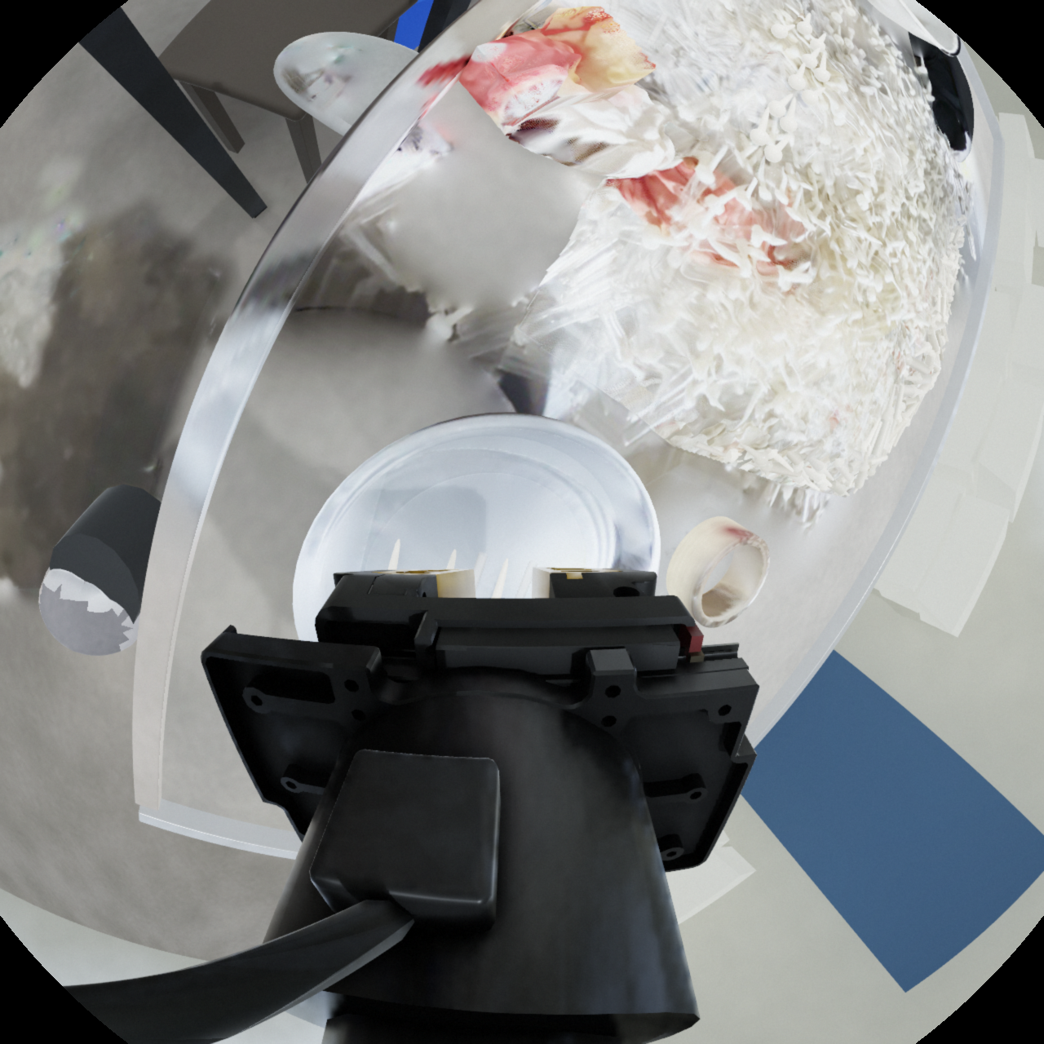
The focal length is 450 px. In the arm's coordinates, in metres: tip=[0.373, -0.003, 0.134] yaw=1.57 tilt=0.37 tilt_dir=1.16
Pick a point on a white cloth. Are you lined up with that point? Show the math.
White cloth: pixel (626, 138)
Going straight down, the gripper lands at: (441, 476)
Error right in the image ≈ 0.113 m
Error up in the image ≈ 0.219 m
Image right, in the arm's axes = (cos(yaw), sin(yaw)) = (cos(1.57), sin(1.57)) = (0.001, 1.000)
Image up, in the arm's axes = (-sin(yaw), cos(yaw)) = (-1.000, 0.001)
Move = error right × image right + error up × image up = 0.113 × (0.001, 1.000) + 0.219 × (-1.000, 0.001) = (-0.219, 0.113) m
New position = tip + move = (0.373, -0.003) + (-0.219, 0.113) = (0.154, 0.110) m
Distance to move = √((-0.219)² + 0.113²) = 0.246 m
Lined up (within 0.02 m)? 0.246 ≥ 0.02, so no
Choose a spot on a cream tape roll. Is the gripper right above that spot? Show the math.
Cream tape roll: pixel (691, 553)
Going straight down, the gripper lands at: (441, 476)
Error right in the image ≈ 0.205 m
Error up in the image ≈ -0.089 m
Image right, in the arm's axes = (cos(yaw), sin(yaw)) = (cos(1.57), sin(1.57)) = (0.001, 1.000)
Image up, in the arm's axes = (-sin(yaw), cos(yaw)) = (-1.000, 0.001)
Move = error right × image right + error up × image up = 0.205 × (0.001, 1.000) + (-0.089) × (-1.000, 0.001) = (0.089, 0.205) m
New position = tip + move = (0.373, -0.003) + (0.089, 0.205) = (0.462, 0.202) m
Distance to move = √(0.089² + 0.205²) = 0.223 m
Lined up (within 0.02 m)? 0.223 ≥ 0.02, so no
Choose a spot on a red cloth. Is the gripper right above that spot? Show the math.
Red cloth: pixel (706, 217)
Going straight down, the gripper lands at: (441, 476)
Error right in the image ≈ 0.192 m
Error up in the image ≈ 0.183 m
Image right, in the arm's axes = (cos(yaw), sin(yaw)) = (cos(1.57), sin(1.57)) = (0.001, 1.000)
Image up, in the arm's axes = (-sin(yaw), cos(yaw)) = (-1.000, 0.001)
Move = error right × image right + error up × image up = 0.192 × (0.001, 1.000) + 0.183 × (-1.000, 0.001) = (-0.183, 0.192) m
New position = tip + move = (0.373, -0.003) + (-0.183, 0.192) = (0.190, 0.189) m
Distance to move = √((-0.183)² + 0.192²) = 0.265 m
Lined up (within 0.02 m)? 0.265 ≥ 0.02, so no
